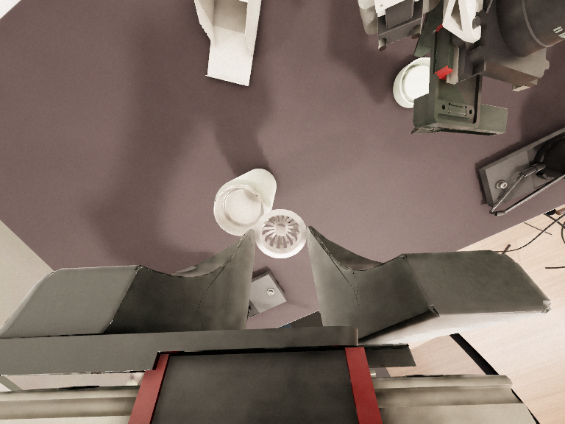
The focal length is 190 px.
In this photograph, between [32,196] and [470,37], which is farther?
[32,196]

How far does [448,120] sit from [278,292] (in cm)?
36.2

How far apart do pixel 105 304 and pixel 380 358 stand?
79 millimetres

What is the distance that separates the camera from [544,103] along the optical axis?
0.30 meters

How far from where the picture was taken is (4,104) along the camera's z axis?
30.9 centimetres

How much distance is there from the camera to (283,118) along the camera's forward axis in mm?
312

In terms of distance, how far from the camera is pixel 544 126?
1.024 feet

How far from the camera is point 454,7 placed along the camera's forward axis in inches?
4.18

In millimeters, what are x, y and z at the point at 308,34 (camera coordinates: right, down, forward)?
(38, -259, 279)

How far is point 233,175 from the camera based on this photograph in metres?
0.34

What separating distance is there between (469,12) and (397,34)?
0.03 m

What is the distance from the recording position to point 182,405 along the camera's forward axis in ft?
0.08

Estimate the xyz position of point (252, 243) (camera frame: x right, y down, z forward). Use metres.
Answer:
(-0.022, 0.023, 0.139)

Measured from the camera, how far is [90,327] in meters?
0.03

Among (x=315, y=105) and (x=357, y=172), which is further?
(x=357, y=172)

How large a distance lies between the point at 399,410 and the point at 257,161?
0.33 metres

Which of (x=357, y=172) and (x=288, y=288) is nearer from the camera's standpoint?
(x=357, y=172)
